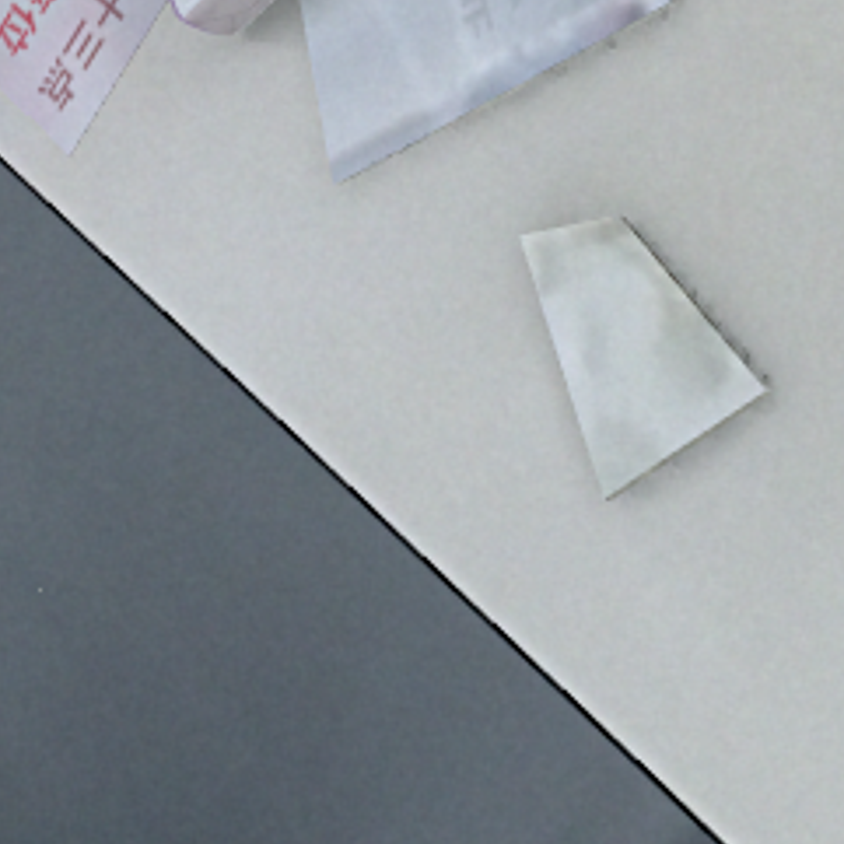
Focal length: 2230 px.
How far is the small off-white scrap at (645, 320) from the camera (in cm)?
58.7
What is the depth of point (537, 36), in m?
0.598
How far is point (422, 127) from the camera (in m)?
0.622
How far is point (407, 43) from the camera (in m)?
0.632
